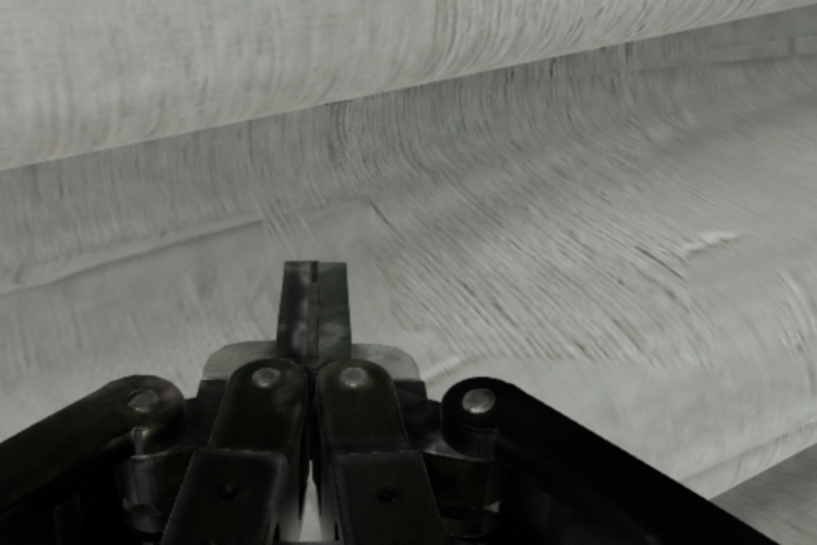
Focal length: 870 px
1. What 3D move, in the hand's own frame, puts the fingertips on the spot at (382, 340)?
2.2cm to the right, 7.4cm down, 10.0cm forward.
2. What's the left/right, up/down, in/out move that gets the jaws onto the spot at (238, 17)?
1.8cm to the left, 4.8cm up, 4.9cm forward.
